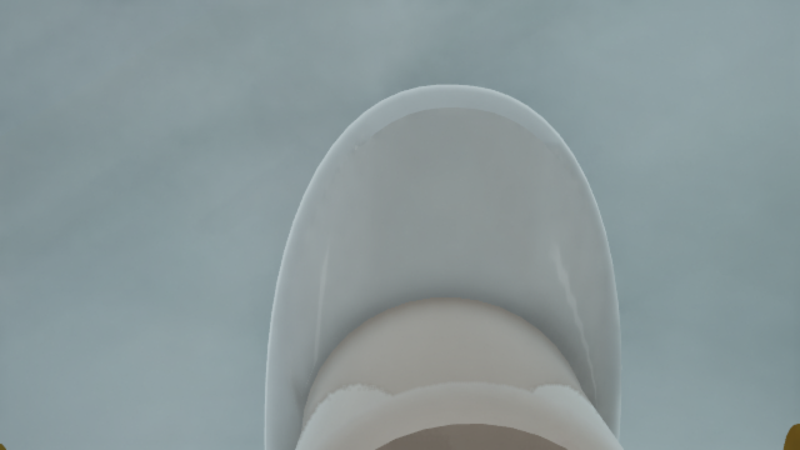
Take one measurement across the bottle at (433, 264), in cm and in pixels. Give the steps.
Physical size ≈ 3.5 cm
Endpoints: (280, 269), (612, 260)
Size in pixels = √((612 − 280)² + (269 − 260)²) = 332 px
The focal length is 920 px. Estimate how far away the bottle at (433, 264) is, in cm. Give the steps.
Distance = focal length × physical size ÷ size in pixels = 920 × 3.5 ÷ 332 = 9.7 cm
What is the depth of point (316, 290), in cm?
9.6
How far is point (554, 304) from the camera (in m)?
0.10
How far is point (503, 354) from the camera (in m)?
0.07
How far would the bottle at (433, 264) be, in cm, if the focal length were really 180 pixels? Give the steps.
Distance = focal length × physical size ÷ size in pixels = 180 × 3.5 ÷ 332 = 1.9 cm
